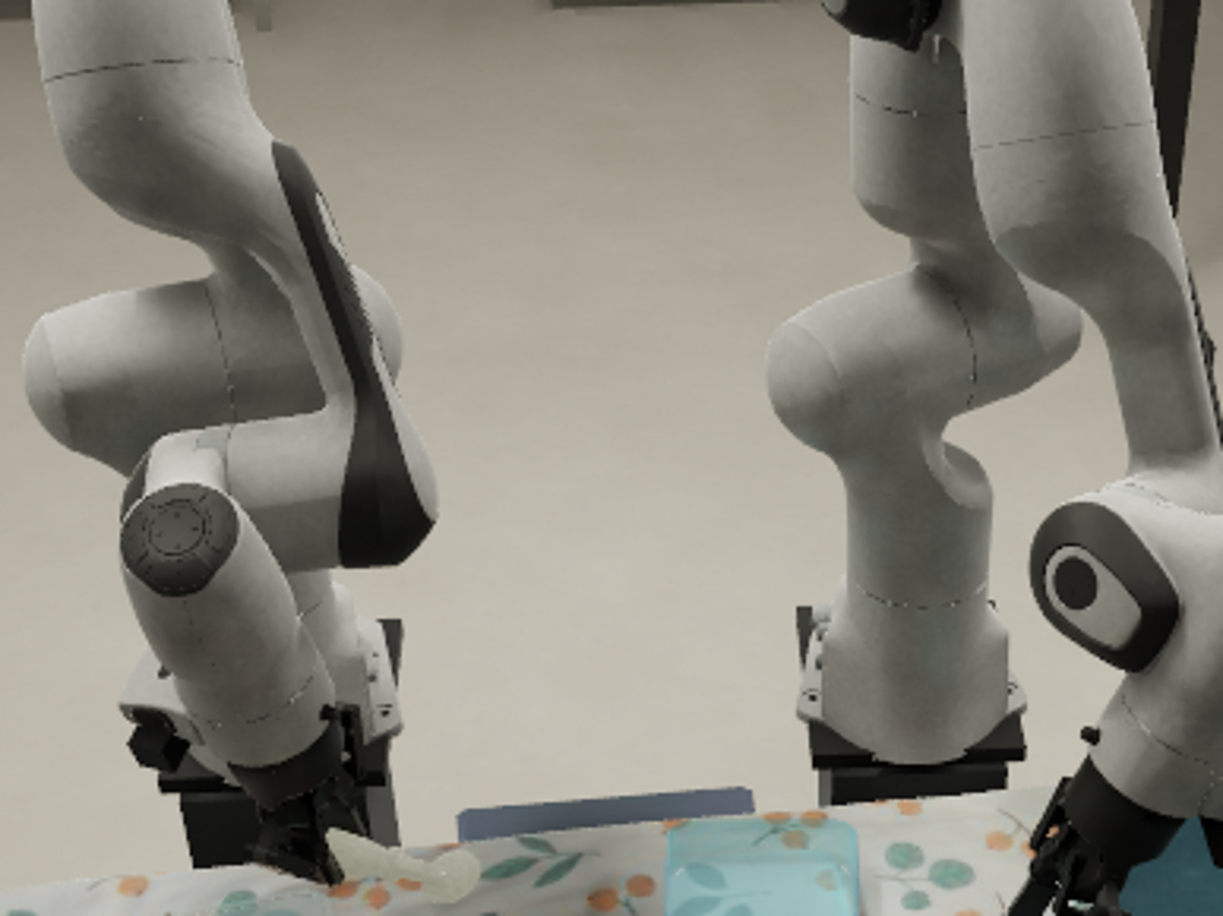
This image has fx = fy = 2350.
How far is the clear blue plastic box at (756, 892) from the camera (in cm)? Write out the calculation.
Real size ~ 14.4 cm
Edges: (664, 892), (859, 892)
Size in pixels = 859 - 664 = 195 px
Depth = focal length * real size / size in pixels = 2350 * 14.4 / 195 = 173.5 cm
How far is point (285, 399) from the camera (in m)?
1.62
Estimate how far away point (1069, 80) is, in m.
1.33
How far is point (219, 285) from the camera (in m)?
1.60
